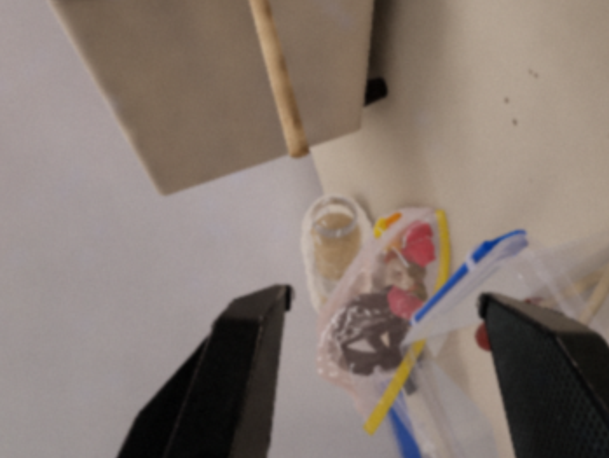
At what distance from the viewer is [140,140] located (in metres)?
0.30

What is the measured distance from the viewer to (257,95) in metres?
0.30

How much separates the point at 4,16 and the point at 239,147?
19.60 inches

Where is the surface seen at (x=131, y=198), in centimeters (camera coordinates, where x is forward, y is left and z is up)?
(68.9, 23.8, 4.4)

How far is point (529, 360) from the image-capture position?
0.263 ft

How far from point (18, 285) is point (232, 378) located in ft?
2.36

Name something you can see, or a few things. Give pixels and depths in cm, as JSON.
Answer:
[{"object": "clear zip bag", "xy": [369, 352], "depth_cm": 40.5}, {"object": "wooden skewer", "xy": [273, 58], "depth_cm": 12.3}]

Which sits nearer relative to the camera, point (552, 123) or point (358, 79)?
point (552, 123)

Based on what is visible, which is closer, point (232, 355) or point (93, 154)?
point (232, 355)

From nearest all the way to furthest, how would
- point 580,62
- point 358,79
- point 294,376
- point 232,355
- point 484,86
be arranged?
point 232,355, point 580,62, point 484,86, point 358,79, point 294,376

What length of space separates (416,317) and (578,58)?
169mm

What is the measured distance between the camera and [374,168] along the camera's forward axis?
45.2cm

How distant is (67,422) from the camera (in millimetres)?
711

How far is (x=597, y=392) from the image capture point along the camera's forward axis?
0.203 ft

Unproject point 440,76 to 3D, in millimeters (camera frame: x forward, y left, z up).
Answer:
(275, -79, 89)

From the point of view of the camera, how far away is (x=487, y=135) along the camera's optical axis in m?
0.25

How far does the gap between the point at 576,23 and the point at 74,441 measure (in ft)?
2.56

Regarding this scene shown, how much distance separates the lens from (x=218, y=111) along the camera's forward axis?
303 mm
